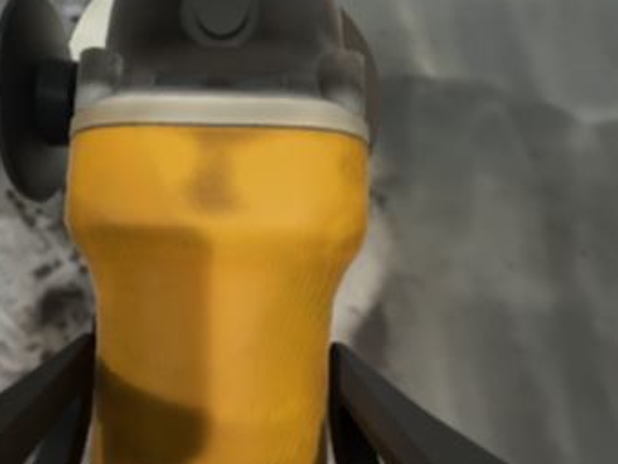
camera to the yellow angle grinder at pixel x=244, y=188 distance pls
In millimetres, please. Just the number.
85
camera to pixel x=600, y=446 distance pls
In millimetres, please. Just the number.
221
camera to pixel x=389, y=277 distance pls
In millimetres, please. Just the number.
224
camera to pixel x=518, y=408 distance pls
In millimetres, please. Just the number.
218
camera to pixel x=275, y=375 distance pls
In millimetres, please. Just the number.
87
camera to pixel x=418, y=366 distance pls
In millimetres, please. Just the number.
215
